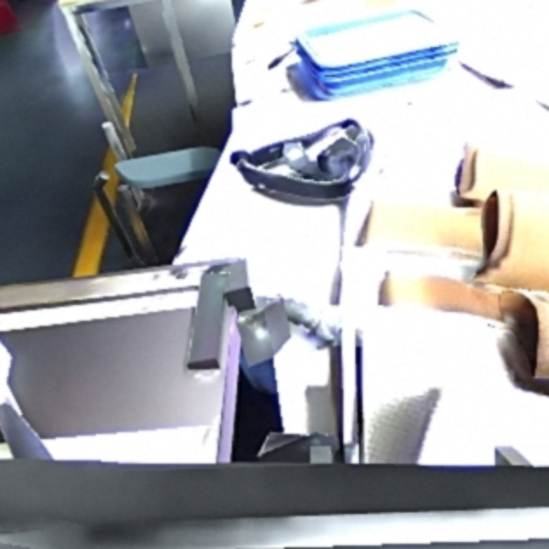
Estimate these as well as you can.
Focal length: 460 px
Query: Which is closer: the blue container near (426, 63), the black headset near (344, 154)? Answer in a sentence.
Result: It looks like the black headset is nearer.
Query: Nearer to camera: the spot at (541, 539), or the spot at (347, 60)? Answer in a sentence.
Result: The closer one is the spot at (541, 539).
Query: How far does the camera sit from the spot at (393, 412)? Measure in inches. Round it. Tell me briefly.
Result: Roughly 13 in.
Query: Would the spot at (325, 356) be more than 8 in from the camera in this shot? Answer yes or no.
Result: Yes.
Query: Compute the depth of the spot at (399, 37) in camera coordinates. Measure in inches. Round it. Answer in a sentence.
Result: It's roughly 32 in from the lens.
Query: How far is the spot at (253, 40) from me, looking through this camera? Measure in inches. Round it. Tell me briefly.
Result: About 41 in from the camera.
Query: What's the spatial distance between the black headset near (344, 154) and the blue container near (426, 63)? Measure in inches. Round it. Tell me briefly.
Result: Straight line: 16 in.
